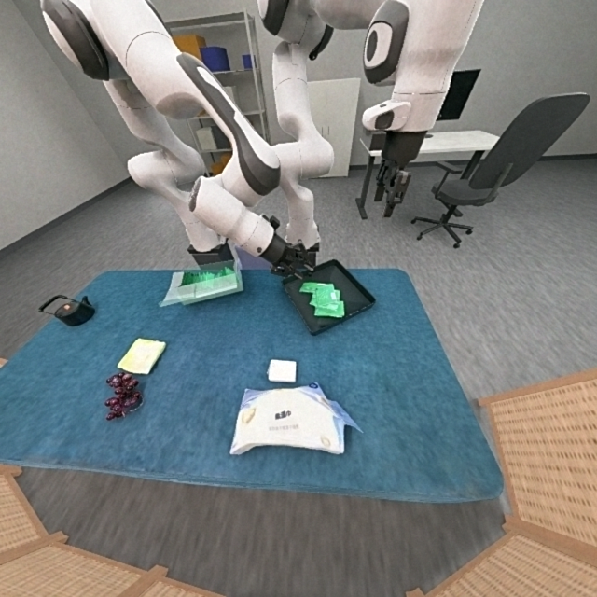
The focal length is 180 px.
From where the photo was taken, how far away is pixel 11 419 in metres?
0.497

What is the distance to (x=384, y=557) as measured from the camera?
753 millimetres

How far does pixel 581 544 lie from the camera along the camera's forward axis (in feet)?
1.884

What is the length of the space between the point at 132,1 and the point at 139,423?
85.8 centimetres

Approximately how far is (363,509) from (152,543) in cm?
96.3

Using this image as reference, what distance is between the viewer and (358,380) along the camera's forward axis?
51.1 centimetres

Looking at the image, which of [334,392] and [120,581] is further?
[120,581]

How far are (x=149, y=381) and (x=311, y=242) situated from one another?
0.793m

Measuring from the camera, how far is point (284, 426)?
0.386 m

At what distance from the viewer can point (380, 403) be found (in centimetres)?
47.2

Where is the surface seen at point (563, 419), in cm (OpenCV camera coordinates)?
(101.1, 46.0, 68.8)

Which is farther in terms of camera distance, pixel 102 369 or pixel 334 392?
pixel 102 369

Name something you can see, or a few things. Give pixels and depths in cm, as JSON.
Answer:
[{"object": "black kettle", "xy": [84, 312], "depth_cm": 68.2}, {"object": "clear box", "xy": [216, 285], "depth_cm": 62.8}, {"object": "pale yellow tissue pack", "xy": [144, 363], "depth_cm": 55.2}, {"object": "small white tissue pack", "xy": [275, 373], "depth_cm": 51.4}, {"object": "black tray", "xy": [319, 325], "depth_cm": 62.3}]

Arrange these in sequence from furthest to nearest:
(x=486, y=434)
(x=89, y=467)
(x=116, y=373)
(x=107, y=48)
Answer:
(x=486, y=434), (x=116, y=373), (x=89, y=467), (x=107, y=48)

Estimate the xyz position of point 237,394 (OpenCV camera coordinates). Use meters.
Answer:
(-0.171, 0.268, 0.505)

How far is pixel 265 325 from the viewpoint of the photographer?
2.103 ft

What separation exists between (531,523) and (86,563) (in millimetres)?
1764

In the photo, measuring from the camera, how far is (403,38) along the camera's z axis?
11.09 inches
